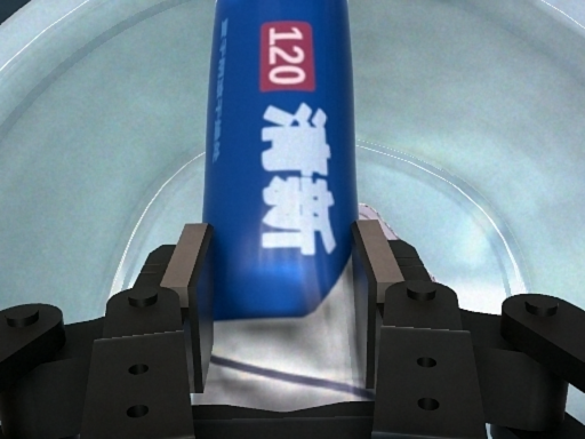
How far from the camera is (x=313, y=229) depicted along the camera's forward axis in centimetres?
14.6

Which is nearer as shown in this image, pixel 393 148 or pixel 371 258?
pixel 371 258

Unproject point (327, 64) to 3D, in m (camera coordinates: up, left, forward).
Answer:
(0.035, -0.008, 0.158)

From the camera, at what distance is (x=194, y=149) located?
277 millimetres

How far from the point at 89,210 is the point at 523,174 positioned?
0.523ft

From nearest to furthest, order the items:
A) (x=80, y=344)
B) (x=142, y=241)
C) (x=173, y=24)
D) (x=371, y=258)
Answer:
(x=80, y=344), (x=371, y=258), (x=173, y=24), (x=142, y=241)

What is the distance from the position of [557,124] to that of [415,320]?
15.3cm

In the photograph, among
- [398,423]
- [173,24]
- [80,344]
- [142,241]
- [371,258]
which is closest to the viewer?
[398,423]

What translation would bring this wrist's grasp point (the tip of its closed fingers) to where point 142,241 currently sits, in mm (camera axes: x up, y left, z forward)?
(3, 56, 113)

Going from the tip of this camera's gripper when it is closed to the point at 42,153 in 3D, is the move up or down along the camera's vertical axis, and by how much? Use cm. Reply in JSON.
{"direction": "up", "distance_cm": 3.3}

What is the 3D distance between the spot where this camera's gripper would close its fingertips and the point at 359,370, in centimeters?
2.8

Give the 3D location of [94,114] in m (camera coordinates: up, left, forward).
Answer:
(0.035, 0.067, 0.235)

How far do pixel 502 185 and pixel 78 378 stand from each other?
0.197 m

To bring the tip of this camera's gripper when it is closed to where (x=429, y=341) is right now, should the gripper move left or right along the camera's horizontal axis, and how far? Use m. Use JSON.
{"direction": "right", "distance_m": 0.020}

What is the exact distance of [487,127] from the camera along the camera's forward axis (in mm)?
255

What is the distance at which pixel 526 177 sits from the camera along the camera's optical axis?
25.5 cm

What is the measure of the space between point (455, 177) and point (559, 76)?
6.5cm

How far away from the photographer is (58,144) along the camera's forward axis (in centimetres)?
22.8

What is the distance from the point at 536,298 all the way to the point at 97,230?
183 mm

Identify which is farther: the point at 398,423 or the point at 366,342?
the point at 366,342

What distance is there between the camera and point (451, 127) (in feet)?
0.861

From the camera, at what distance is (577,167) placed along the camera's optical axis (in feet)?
0.775

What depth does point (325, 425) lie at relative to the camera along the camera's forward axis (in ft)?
0.277

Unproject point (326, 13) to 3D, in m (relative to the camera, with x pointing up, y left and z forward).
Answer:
(0.048, -0.008, 0.162)

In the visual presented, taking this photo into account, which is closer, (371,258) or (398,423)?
(398,423)

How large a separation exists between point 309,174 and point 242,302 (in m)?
0.031

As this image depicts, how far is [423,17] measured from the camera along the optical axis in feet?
0.763
